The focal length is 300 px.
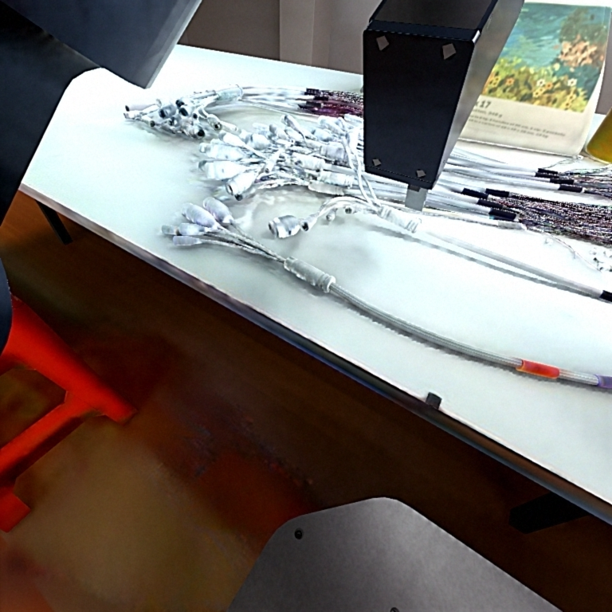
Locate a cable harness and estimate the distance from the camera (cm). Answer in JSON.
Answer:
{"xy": [287, 221], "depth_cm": 32.4}

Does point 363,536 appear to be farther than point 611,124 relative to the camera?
No

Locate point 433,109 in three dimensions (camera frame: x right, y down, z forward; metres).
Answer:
(0.055, -0.085, 0.131)

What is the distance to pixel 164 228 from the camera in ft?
1.033

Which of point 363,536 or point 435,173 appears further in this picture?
point 363,536

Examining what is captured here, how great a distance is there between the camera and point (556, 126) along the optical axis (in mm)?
561

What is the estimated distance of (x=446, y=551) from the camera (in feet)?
1.334

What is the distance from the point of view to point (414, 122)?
0.141 m

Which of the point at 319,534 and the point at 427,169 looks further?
the point at 319,534

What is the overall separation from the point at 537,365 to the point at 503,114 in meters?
0.583

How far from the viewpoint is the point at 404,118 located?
14.1 centimetres

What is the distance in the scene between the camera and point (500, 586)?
15.14 inches

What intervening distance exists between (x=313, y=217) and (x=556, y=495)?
32.14 inches

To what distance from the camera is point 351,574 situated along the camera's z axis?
384 millimetres

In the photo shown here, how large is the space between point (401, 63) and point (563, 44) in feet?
2.263

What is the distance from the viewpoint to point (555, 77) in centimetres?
53.8

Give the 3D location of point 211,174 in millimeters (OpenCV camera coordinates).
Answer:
(-113, -156, 360)

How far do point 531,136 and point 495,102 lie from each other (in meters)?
0.098
